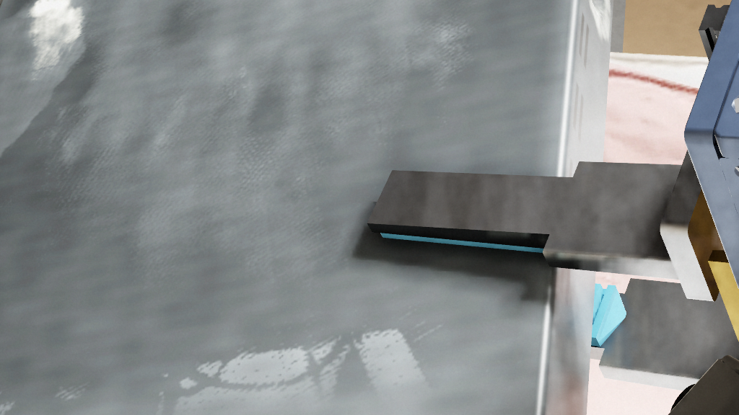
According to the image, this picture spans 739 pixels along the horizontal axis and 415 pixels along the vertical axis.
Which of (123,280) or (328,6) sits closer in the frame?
(123,280)

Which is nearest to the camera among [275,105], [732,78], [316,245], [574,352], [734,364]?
[732,78]

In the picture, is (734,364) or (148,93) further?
(148,93)

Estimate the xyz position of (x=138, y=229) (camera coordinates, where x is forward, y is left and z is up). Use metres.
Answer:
(0.451, 0.062, -0.006)

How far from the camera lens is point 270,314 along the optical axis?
16.25 inches

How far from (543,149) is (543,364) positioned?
6.4 cm

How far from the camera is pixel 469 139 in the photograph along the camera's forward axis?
0.426 metres

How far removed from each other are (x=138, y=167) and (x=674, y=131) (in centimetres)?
19.6

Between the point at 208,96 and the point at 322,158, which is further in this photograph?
the point at 208,96

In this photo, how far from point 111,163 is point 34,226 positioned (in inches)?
1.09

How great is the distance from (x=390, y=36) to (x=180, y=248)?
0.271ft

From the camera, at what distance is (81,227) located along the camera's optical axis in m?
0.460

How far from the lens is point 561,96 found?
0.423 metres

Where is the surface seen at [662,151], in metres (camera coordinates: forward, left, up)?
(0.564, -0.098, 0.019)

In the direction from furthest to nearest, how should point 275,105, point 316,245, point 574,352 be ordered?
1. point 275,105
2. point 316,245
3. point 574,352

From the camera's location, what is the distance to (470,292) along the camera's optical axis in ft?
1.290

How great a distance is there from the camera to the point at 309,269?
418 millimetres

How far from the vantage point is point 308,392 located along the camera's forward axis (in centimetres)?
39.3

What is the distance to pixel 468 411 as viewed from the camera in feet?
1.220

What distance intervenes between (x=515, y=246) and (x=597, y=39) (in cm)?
8.9

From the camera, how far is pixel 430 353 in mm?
386

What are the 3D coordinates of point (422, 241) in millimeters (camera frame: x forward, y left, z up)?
(409, -13, -8)

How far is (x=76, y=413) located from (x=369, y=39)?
130mm
